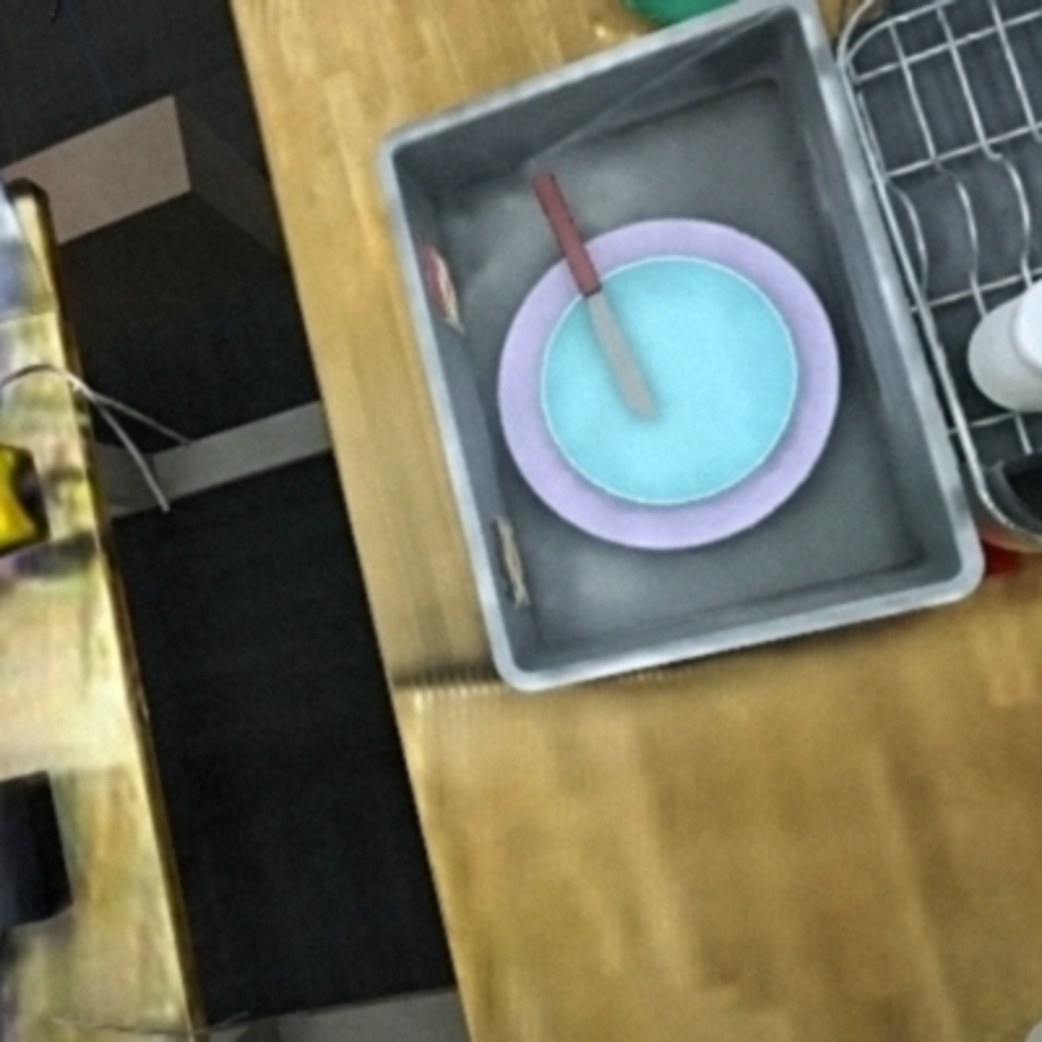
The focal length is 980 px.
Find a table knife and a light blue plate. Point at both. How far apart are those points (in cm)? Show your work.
Table knife: pixel (563, 225), depth ≈ 72.0 cm
Light blue plate: pixel (689, 313), depth ≈ 72.3 cm
Gap across the image ≈ 11.3 cm
Depth gap = 72.3 − 72.0 = 0.3 cm
Straight-line distance = √(gap across the image² + depth gap²) = √(11.3² + 0.3²) = 11.3 cm
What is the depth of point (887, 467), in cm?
68.7
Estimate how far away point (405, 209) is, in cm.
67.2
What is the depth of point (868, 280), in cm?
61.2
